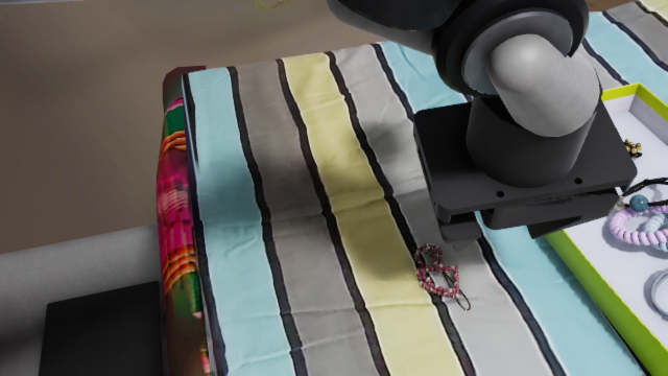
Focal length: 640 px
The distance separating the pink beaded hair accessory seen at [440, 269] and the black hair tie seen at [643, 204] is roughly 15.7 cm.
Measured from the camera, the farther of the black hair tie seen at [643, 204] and the surface at [12, 266] is the surface at [12, 266].
Seen from the camera, the pink beaded hair accessory seen at [440, 269] lies at a depth of 45.5 cm.
